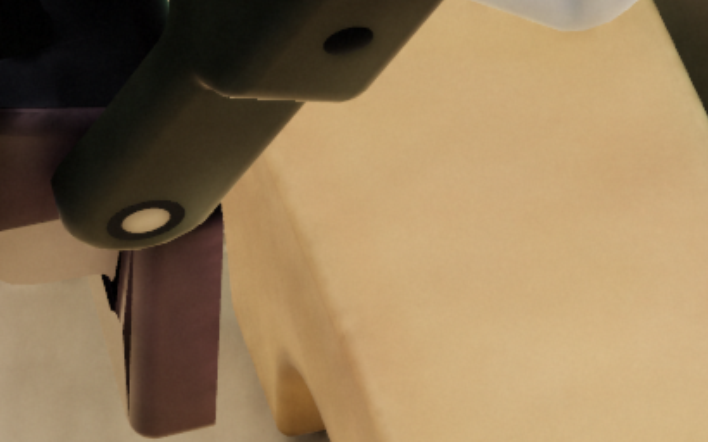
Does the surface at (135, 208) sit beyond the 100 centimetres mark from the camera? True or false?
false
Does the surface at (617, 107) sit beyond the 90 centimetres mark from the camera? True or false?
false
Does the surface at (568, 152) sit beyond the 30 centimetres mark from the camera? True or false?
true
